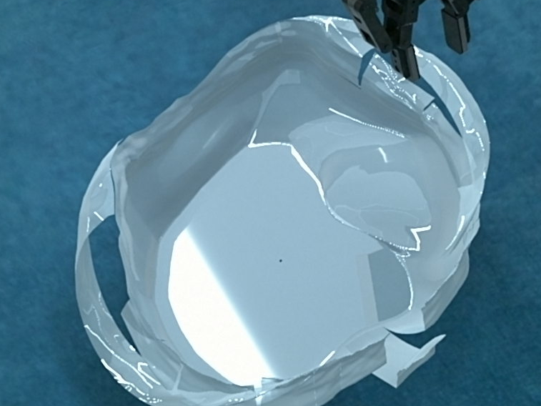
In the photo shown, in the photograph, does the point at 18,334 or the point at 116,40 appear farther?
the point at 116,40

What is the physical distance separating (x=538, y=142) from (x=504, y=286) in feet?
0.517

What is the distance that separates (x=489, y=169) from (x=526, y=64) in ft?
0.411

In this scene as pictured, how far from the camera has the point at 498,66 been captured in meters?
2.150

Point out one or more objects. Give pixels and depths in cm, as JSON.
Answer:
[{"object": "clear plastic container", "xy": [331, 194], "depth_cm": 205.8}]

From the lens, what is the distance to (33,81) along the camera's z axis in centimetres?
214.8

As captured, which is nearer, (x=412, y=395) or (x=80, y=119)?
(x=412, y=395)

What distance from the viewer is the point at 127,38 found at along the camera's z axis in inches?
85.65

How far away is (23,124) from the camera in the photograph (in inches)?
83.41

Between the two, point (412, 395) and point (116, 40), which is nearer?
point (412, 395)

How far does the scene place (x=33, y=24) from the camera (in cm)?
218.7

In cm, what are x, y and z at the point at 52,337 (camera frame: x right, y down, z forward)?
(-18.3, 11.3, 198.5)

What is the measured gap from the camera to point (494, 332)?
1.982 m

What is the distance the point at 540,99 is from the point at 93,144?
402mm

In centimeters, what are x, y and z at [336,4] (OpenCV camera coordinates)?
(6.2, -18.4, 219.6)

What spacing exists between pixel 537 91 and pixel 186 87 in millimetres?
315

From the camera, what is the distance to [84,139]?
6.917 feet

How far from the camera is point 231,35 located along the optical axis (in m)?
2.176
